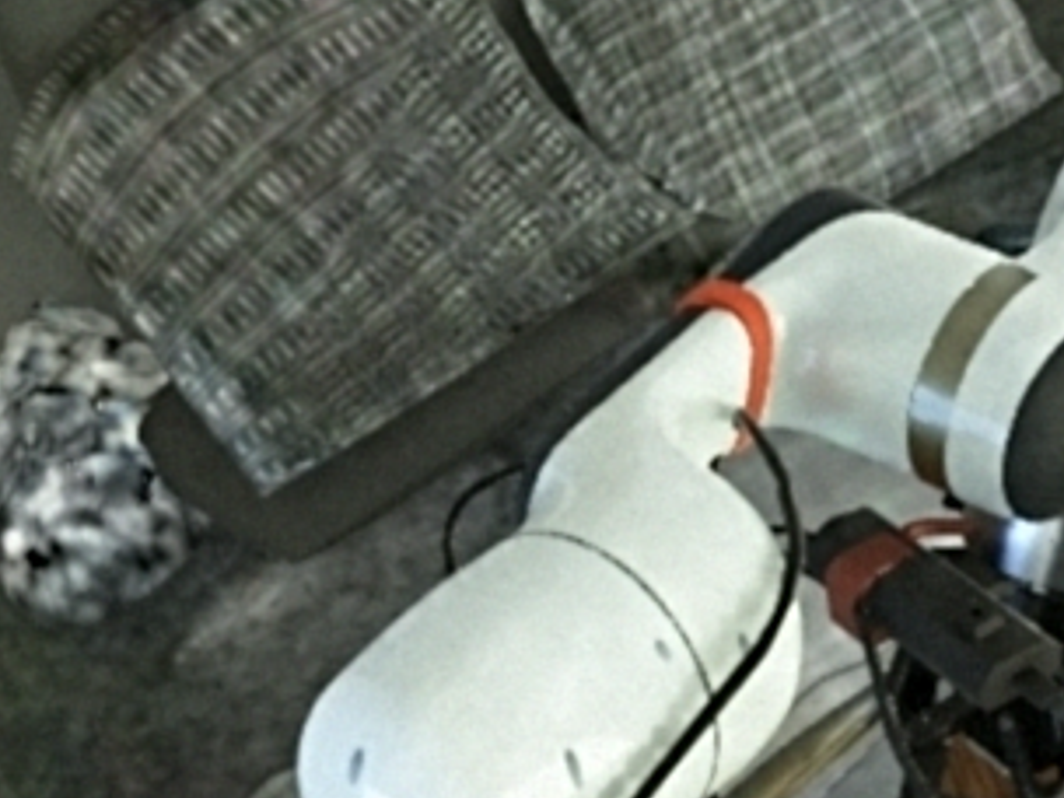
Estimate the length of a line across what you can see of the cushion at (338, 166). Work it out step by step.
Actual size ~ 46.1 cm
Opposite edges: (133, 325), (507, 36)
Apparent size = sqrt((507 - 133)**2 + (325 - 36)**2) = 473 px
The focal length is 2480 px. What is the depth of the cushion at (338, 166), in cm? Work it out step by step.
Depth = focal length * actual size / apparent size = 2480 * 46.1 / 473 = 241.7 cm
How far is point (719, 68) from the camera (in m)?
2.515
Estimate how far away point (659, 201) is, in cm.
244.7
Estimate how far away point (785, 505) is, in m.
0.856
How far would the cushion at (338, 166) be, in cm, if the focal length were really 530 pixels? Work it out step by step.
Depth = focal length * actual size / apparent size = 530 * 46.1 / 473 = 51.7 cm
